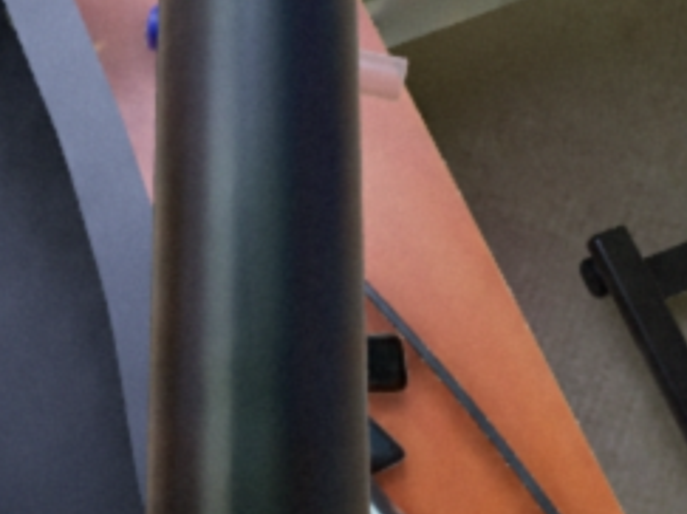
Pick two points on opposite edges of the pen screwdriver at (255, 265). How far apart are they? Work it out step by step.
Actual span ~ 1.8 cm
Edges: (152, 265), (364, 265)
Span in pixels = 364 - 152 = 212 px
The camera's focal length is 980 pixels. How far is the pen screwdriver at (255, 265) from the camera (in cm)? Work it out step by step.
Depth = focal length * actual span / span in pixels = 980 * 1.8 / 212 = 8.3 cm
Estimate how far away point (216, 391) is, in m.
0.08
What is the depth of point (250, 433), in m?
0.08
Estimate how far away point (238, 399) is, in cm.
7.8
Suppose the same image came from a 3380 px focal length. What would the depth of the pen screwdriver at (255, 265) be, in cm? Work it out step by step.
Depth = focal length * actual span / span in pixels = 3380 * 1.8 / 212 = 28.7 cm
